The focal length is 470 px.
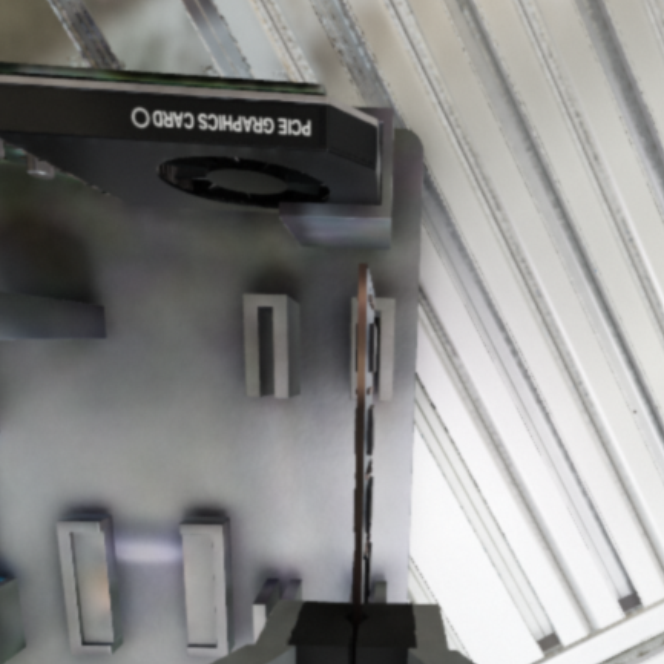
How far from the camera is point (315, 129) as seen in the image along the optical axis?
4.59 inches

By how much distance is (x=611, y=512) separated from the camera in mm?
172

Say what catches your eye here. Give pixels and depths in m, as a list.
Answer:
- graphics card (8,108): 0.124 m
- ram (361,557): 0.073 m

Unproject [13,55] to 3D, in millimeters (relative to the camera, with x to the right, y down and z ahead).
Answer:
(-106, -85, 222)

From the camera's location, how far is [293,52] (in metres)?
0.210

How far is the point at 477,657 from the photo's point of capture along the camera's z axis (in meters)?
0.173

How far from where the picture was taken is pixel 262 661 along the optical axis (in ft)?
0.191

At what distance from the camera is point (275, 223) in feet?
0.640

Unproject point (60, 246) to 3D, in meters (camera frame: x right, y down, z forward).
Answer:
(-0.093, -0.021, 0.205)

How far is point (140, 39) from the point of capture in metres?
0.216

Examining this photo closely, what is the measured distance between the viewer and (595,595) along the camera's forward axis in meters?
0.169
